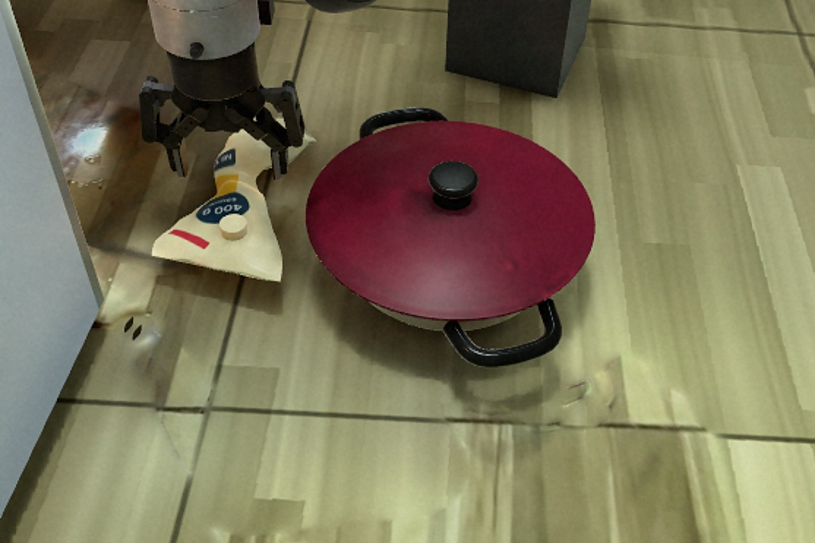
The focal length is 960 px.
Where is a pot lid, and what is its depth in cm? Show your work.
Location: (479, 195)
Edge pixels: (306, 221), (595, 221)
Size in the image = 595 − 306 = 289 px
True size ≈ 26.4 cm
Distance = focal length × true size ÷ size in the image = 960 × 26.4 ÷ 289 = 87.7 cm
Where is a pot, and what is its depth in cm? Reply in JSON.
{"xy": [546, 313], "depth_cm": 81.4}
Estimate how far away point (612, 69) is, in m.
1.180
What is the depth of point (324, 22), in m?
1.217
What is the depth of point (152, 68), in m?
1.128
